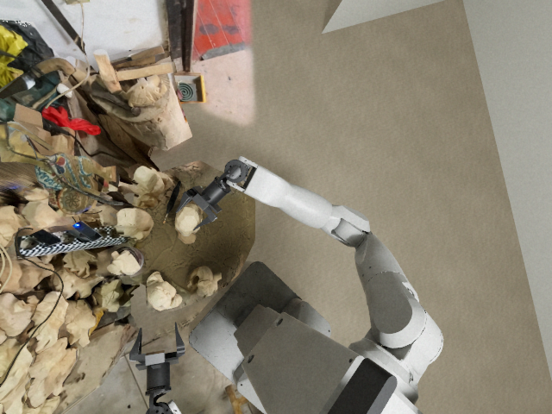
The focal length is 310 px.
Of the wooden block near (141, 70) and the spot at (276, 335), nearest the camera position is the spot at (276, 335).
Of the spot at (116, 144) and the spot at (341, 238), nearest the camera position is the spot at (341, 238).
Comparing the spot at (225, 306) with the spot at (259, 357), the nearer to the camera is the spot at (259, 357).
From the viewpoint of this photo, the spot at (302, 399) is 533 millimeters away.
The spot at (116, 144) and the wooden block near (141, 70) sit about 316 millimeters from each other.
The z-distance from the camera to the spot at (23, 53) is 1066 millimeters.
